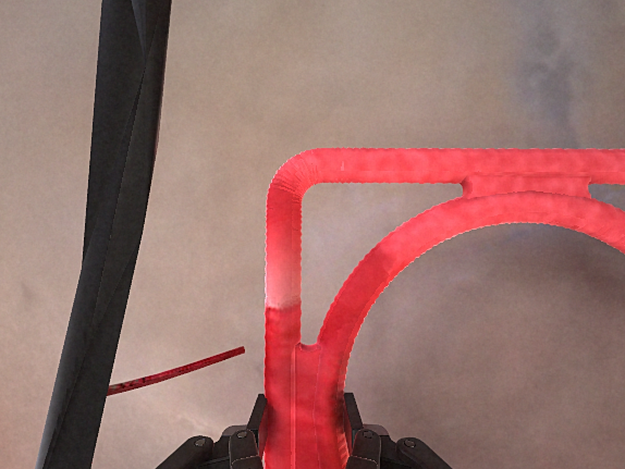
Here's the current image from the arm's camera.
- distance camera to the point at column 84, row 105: 36.4 centimeters.
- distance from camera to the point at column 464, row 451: 26.5 centimeters.
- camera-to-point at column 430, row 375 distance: 27.4 centimeters.
